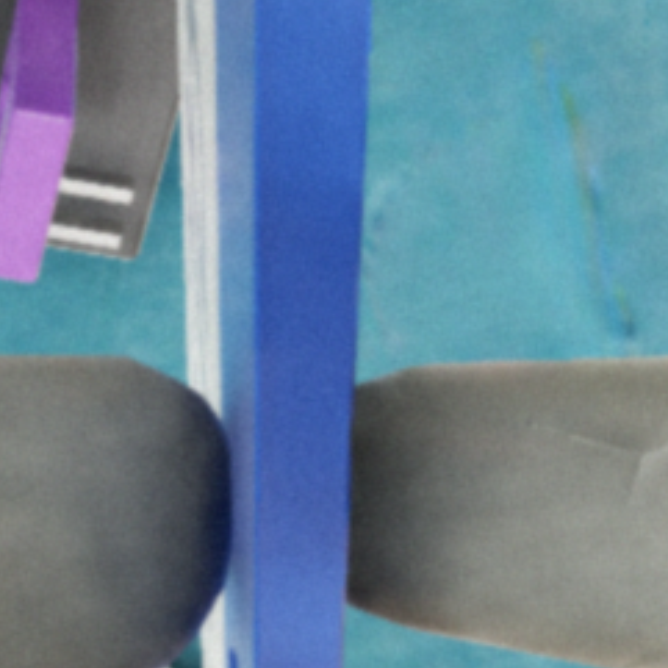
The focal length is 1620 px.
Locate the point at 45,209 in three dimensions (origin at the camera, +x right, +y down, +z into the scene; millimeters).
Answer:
(-42, -18, 239)

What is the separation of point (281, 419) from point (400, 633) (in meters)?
0.351

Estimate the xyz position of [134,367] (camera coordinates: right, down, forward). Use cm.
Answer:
(-1.0, 0.2, 8.5)

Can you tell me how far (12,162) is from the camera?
0.233 meters

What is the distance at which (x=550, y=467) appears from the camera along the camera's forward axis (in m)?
0.075

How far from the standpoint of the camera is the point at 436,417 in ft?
0.263

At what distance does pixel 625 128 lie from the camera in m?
0.325

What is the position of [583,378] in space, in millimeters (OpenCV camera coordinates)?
(12, 2, 78)

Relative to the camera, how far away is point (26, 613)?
7.8 cm

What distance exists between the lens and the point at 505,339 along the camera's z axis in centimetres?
35.5

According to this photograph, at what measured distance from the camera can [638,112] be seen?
323mm

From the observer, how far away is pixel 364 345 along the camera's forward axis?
0.351 meters

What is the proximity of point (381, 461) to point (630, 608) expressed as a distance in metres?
0.015

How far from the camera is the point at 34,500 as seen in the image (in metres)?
0.077
